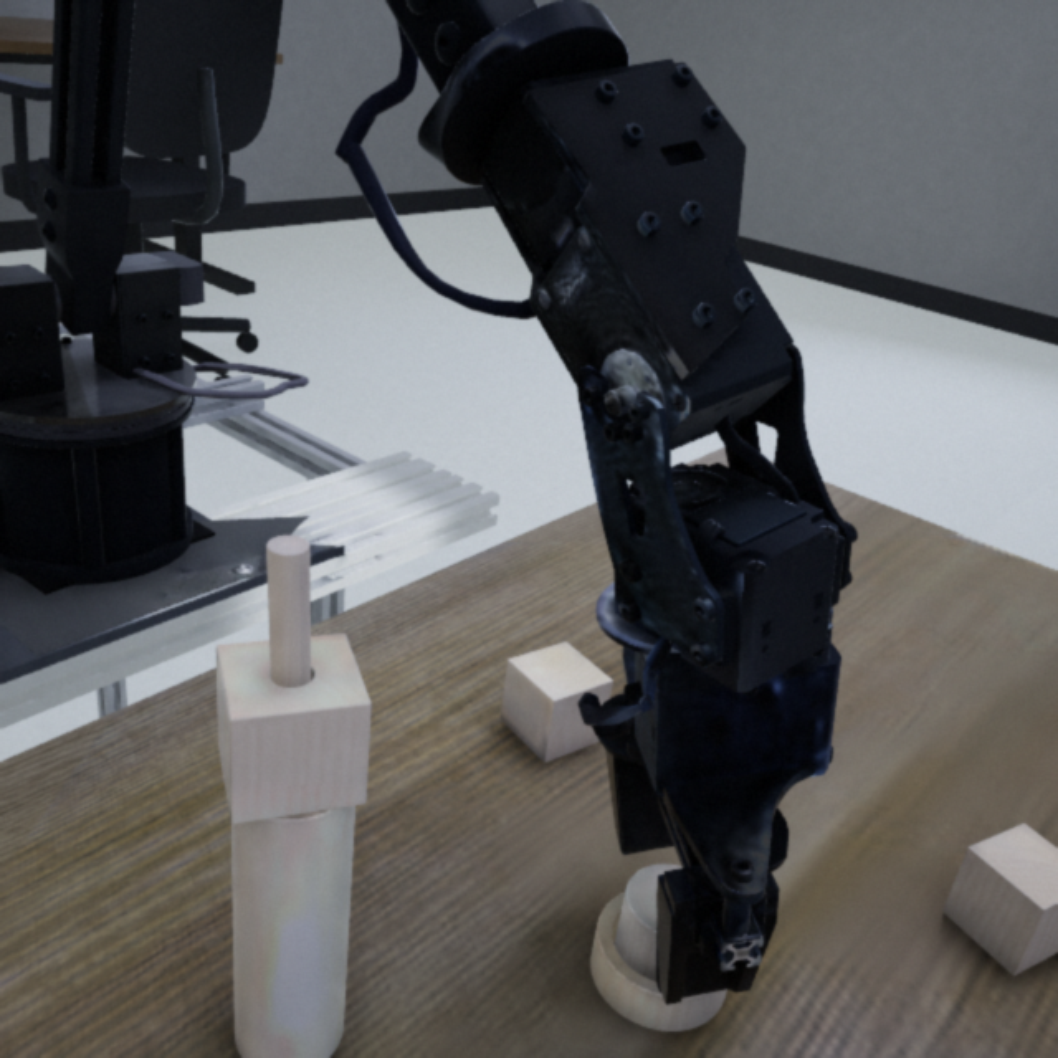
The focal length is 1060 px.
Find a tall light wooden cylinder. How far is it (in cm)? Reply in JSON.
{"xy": [278, 1004], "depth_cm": 26.8}
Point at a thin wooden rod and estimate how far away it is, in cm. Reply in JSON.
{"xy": [285, 632], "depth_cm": 22.9}
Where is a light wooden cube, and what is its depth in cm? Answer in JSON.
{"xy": [1024, 880], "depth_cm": 33.7}
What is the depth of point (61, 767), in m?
0.38
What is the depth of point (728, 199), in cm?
23.4
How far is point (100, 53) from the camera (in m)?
0.39
